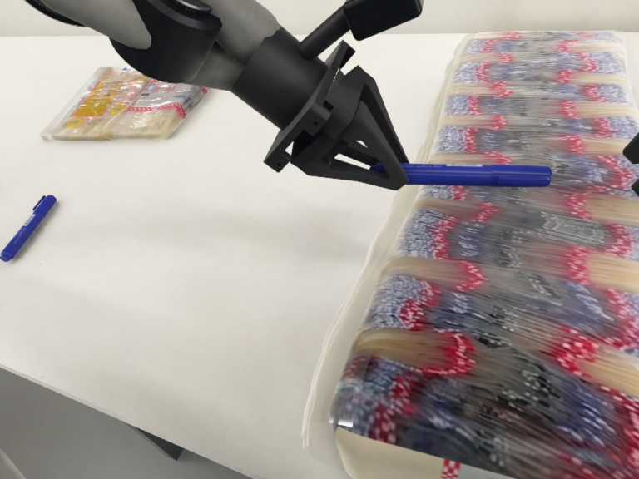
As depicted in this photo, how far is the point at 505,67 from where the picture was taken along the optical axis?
0.552 m

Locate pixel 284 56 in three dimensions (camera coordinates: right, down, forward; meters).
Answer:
(-0.023, -0.119, 0.274)

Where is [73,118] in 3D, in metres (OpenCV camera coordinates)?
(-0.500, -0.246, 0.855)

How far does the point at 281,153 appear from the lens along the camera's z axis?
286mm

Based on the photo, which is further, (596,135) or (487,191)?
(596,135)

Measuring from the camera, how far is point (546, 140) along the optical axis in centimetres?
43.3

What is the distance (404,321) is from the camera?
0.304m

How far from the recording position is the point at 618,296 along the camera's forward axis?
293 millimetres

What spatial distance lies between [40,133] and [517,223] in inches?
35.65

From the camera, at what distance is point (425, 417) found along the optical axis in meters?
0.256

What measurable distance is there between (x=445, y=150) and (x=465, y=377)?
0.261m

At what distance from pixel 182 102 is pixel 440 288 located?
0.682 metres

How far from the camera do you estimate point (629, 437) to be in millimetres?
238

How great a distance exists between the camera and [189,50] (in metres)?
0.250

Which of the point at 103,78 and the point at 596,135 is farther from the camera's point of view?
the point at 103,78

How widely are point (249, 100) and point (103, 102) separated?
72.1cm

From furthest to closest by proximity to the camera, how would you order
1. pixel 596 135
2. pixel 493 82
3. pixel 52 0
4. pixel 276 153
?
1. pixel 493 82
2. pixel 596 135
3. pixel 276 153
4. pixel 52 0
